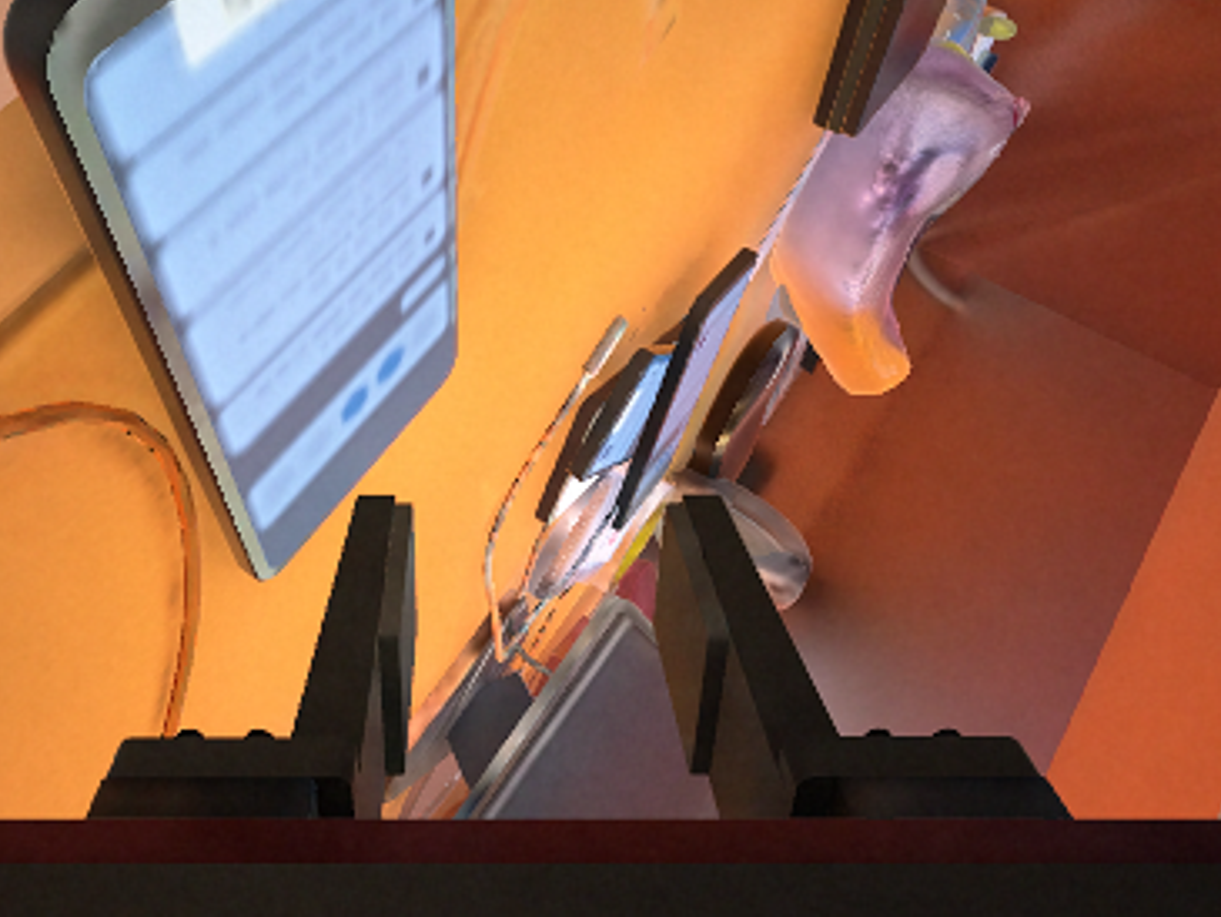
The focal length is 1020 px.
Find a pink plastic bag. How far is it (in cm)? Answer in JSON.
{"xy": [908, 172], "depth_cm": 59.0}
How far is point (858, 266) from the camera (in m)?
0.608
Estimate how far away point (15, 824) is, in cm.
10.1
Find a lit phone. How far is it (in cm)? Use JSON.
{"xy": [299, 266], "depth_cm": 18.7}
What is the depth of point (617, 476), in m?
0.555
